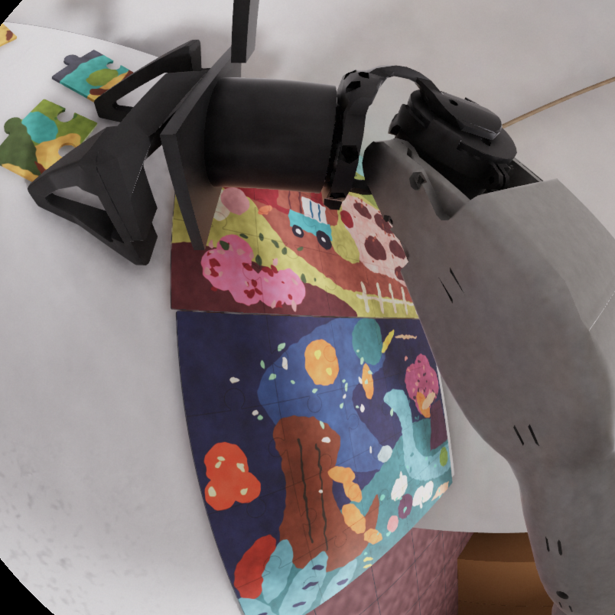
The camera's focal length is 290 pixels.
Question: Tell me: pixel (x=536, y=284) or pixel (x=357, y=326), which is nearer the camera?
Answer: pixel (x=536, y=284)

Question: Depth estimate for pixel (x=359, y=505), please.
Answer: 19.9 centimeters

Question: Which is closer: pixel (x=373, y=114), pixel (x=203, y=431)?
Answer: pixel (x=203, y=431)

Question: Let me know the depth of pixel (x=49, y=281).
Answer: 10.8 centimeters

